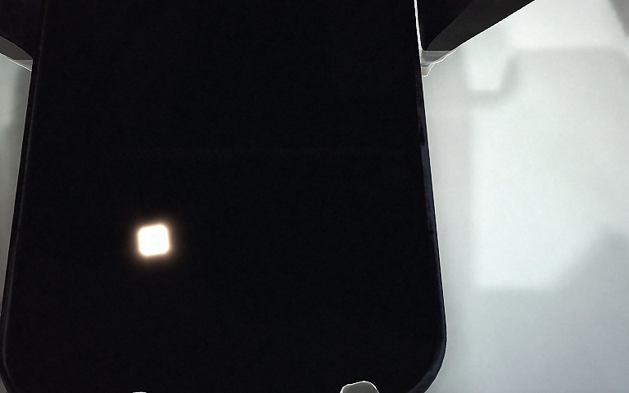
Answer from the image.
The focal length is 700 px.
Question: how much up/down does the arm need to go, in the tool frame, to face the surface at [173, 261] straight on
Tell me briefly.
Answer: Offset is 0.3 centimetres up.

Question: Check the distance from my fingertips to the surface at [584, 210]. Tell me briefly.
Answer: Around 10.3 centimetres, I'd say.

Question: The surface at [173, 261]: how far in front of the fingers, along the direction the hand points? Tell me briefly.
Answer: 3.5 centimetres.

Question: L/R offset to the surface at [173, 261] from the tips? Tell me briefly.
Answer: Close to 1.6 centimetres left.

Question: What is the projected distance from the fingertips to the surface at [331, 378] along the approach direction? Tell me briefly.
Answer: Roughly 1.8 centimetres ahead of the tips.

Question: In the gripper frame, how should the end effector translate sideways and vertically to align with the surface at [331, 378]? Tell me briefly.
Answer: Move the gripper 1.4 centimetres right and 1.1 centimetres down.

